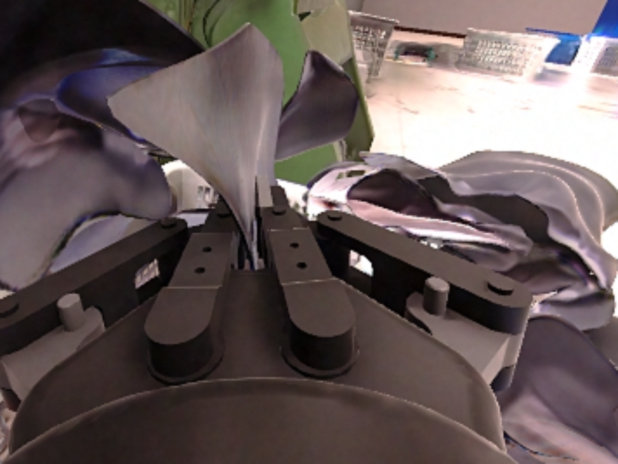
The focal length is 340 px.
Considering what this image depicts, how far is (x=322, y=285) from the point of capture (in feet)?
0.244

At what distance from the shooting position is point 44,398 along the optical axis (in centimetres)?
5.8

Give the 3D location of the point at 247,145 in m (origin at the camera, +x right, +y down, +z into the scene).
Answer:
(-0.021, -0.028, 0.105)

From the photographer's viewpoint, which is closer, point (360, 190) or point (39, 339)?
point (39, 339)

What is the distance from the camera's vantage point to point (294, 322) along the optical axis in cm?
6.5

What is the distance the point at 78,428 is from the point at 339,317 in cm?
4.4

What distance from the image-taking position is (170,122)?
0.247ft

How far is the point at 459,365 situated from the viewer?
71 mm

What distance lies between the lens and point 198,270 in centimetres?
8.2

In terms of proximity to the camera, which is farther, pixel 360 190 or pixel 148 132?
pixel 360 190

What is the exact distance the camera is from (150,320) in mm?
63

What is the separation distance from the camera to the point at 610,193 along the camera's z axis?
365 millimetres

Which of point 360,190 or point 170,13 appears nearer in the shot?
point 360,190

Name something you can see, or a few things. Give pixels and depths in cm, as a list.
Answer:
- dark grey curved sheet [94,44]: 9.1 cm

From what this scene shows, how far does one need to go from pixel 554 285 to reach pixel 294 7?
17.78 inches

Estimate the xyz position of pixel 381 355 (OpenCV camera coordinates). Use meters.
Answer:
(0.012, 0.021, 0.072)

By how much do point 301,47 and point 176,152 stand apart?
19.79 inches

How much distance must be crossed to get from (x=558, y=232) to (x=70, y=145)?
0.327m
